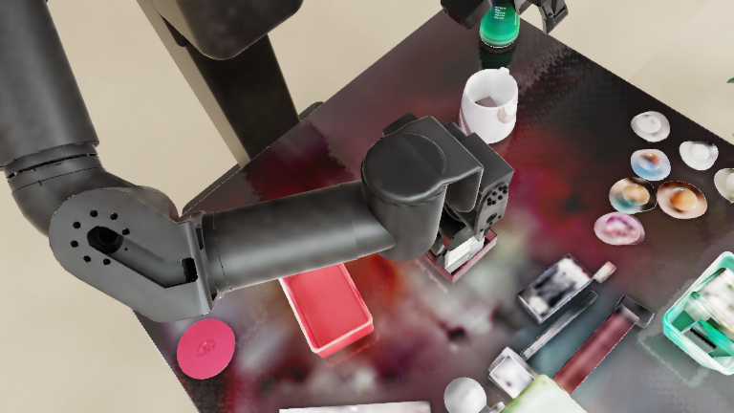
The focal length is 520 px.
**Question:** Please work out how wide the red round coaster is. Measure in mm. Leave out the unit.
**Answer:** 90

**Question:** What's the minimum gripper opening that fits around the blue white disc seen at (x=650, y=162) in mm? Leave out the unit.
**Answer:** 60

